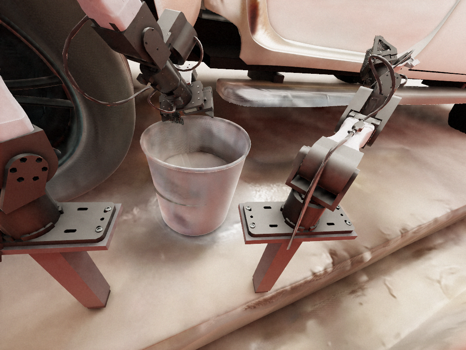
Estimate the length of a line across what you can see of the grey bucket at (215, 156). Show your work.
Real size ≈ 38.7 cm
Edge pixels: (187, 115), (218, 226)
Size in the image = √((218 − 187)² + (226 − 115)²) = 115 px
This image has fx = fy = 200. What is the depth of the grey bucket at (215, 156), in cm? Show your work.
Depth = focal length × real size ÷ size in the image = 200 × 38.7 ÷ 115 = 67.3 cm
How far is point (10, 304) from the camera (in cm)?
46.7
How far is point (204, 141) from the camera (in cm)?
72.2
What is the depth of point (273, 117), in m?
1.526
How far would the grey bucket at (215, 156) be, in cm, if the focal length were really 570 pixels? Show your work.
Depth = focal length × real size ÷ size in the image = 570 × 38.7 ÷ 115 = 191.8 cm
